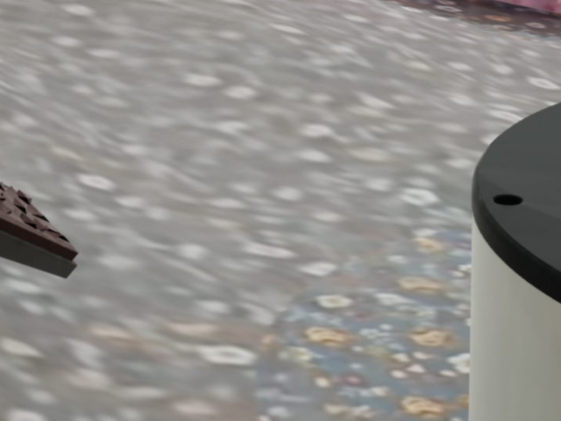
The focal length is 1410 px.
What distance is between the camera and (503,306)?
317 millimetres

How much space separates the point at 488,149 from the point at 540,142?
0.053 ft

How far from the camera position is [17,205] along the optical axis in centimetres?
25.5

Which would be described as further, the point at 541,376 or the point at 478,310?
the point at 478,310

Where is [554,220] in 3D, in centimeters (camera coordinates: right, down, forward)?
(6.2, 0.2, 32.0)

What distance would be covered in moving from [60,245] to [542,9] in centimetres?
70.7

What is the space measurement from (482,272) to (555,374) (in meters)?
0.04

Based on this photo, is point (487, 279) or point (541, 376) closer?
point (541, 376)

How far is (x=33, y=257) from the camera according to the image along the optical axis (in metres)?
0.25

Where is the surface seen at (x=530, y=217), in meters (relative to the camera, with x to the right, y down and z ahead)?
(0.056, 0.002, 0.321)

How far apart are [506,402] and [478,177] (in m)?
0.06

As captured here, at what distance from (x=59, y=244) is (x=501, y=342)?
0.373ft

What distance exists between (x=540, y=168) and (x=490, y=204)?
0.03 meters

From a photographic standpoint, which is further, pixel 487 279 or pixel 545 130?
pixel 545 130

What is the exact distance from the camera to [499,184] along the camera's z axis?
0.34 m

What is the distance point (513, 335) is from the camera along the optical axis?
0.31 metres

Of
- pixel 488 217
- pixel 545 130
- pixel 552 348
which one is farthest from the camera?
pixel 545 130

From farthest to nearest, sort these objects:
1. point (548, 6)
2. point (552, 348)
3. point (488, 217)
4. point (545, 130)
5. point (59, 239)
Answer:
1. point (548, 6)
2. point (545, 130)
3. point (488, 217)
4. point (552, 348)
5. point (59, 239)

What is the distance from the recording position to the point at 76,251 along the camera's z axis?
26.1 centimetres

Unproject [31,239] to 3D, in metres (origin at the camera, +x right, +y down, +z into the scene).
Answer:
(-0.044, 0.005, 0.248)

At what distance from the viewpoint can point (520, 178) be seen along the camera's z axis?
346mm

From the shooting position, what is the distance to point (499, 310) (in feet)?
1.05

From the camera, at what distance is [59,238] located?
0.26 meters
